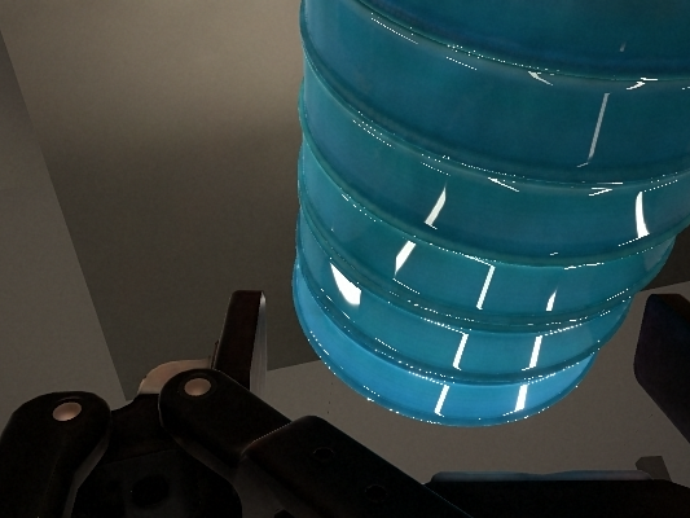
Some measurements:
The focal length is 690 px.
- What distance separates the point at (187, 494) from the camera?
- About 106 mm.
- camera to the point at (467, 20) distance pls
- The depth is 76 mm.
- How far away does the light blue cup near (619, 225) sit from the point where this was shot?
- It's 97 mm away.
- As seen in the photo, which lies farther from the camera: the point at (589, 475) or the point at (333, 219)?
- the point at (333, 219)
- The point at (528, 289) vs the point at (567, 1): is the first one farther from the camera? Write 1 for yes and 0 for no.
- 1
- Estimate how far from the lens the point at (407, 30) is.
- 80 mm or so.
